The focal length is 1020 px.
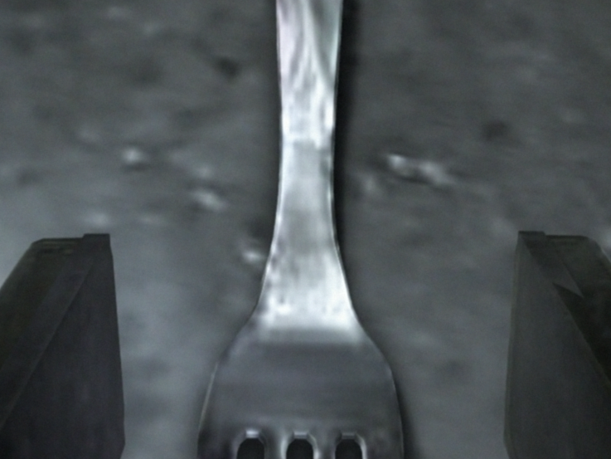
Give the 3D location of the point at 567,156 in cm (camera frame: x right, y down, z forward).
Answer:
(3.8, -1.0, 14.7)

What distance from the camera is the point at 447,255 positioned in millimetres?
140

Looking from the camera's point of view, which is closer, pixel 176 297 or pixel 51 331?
pixel 51 331

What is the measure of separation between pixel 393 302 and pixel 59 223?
1.87 inches

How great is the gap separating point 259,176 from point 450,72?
0.033 metres

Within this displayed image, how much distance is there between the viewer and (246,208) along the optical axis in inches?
5.64

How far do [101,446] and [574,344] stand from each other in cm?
4.2

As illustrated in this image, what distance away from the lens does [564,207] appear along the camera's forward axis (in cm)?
14.3

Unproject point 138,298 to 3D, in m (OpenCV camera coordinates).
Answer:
(-0.023, 0.009, 0.138)

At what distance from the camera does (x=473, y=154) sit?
14.7 centimetres

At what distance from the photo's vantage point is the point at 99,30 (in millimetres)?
155

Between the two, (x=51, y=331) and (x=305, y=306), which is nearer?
(x=51, y=331)

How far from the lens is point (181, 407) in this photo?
132mm

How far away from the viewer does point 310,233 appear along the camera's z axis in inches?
5.42

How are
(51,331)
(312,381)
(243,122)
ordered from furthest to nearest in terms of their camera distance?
1. (243,122)
2. (312,381)
3. (51,331)

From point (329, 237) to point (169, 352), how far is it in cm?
2.6

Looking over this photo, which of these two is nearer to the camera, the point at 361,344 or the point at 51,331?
the point at 51,331

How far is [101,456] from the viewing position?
90 mm

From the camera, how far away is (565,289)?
0.263 feet

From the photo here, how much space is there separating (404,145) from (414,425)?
41 millimetres

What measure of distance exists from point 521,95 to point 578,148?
0.038ft

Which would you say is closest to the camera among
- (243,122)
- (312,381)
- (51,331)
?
(51,331)

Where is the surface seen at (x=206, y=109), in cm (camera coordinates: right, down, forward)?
(-1.5, -1.7, 15.0)
